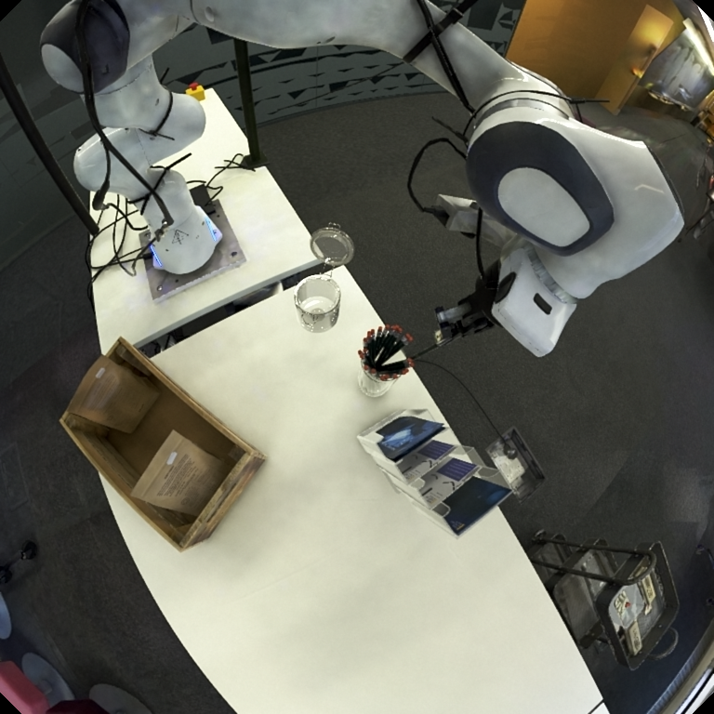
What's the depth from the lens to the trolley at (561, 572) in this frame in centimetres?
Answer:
85.4 cm
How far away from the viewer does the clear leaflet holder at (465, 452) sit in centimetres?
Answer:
46.5 cm
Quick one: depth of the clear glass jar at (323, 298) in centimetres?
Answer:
76.0 cm
